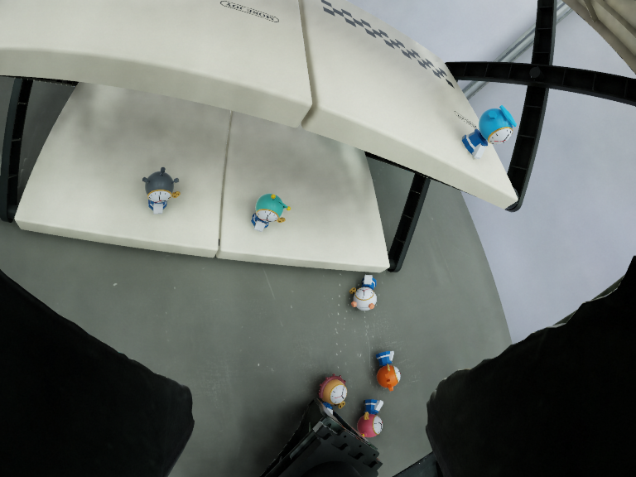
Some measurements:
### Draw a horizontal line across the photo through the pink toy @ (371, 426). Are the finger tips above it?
yes

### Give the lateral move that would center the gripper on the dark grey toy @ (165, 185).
0.138m left

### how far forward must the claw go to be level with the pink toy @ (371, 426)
0.216m

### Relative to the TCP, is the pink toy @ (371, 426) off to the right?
yes

